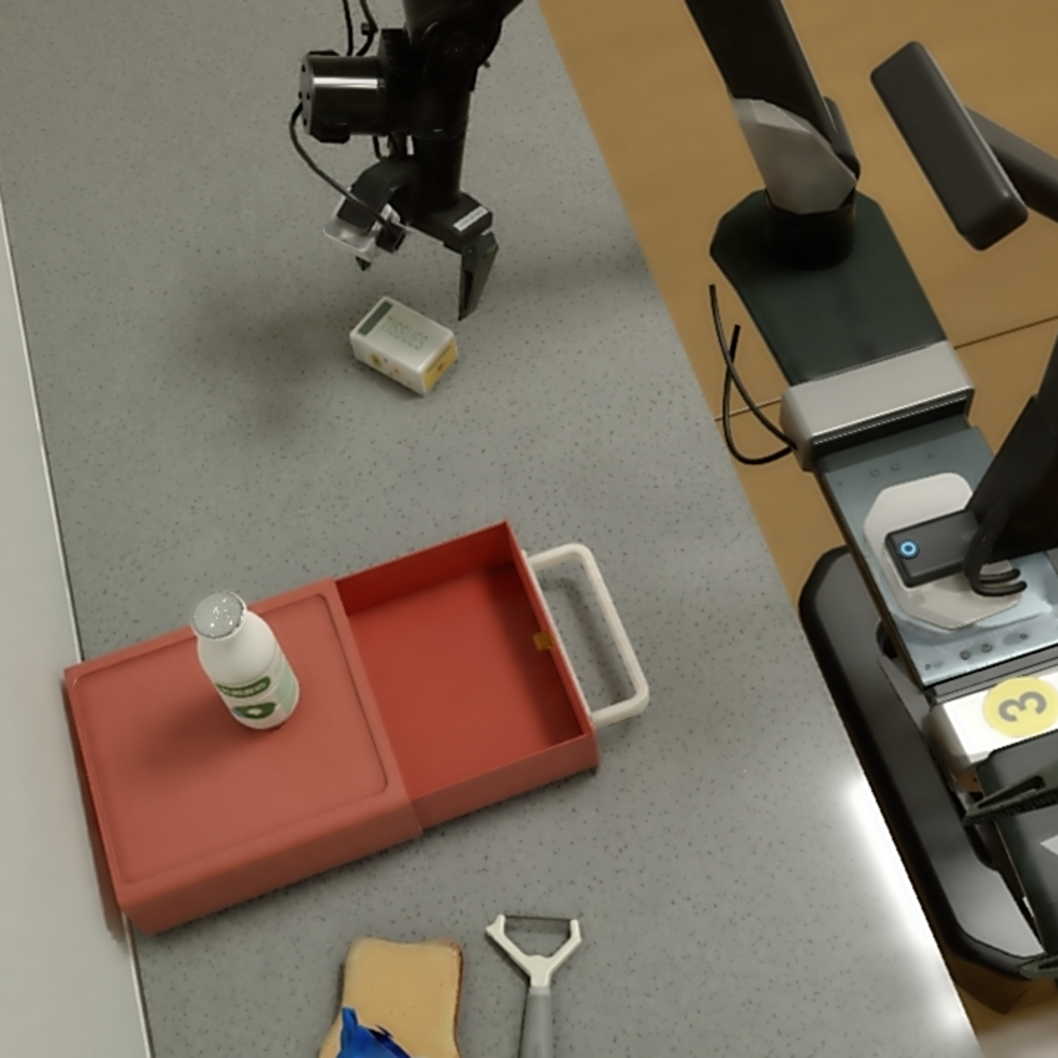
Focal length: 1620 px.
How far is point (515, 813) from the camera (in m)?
1.205
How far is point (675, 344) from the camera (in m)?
1.411
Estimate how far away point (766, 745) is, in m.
1.222
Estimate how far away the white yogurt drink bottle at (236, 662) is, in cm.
106.6
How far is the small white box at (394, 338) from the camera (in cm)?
138.9
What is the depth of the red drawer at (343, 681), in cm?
121.1
